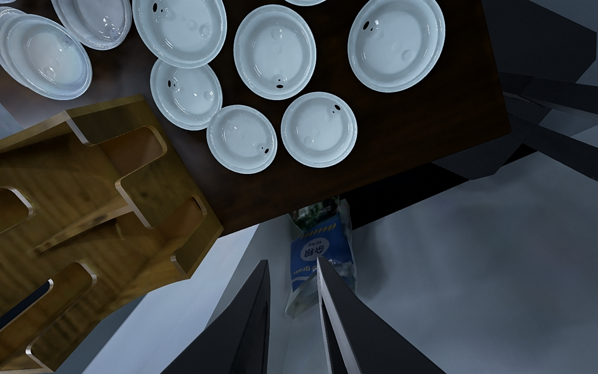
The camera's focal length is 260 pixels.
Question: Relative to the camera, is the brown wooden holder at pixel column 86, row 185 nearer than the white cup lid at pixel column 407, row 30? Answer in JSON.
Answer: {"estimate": false}

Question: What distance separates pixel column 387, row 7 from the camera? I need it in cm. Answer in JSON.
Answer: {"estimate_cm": 25.8}

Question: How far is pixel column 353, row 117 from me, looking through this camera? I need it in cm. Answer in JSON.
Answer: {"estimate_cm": 29.8}

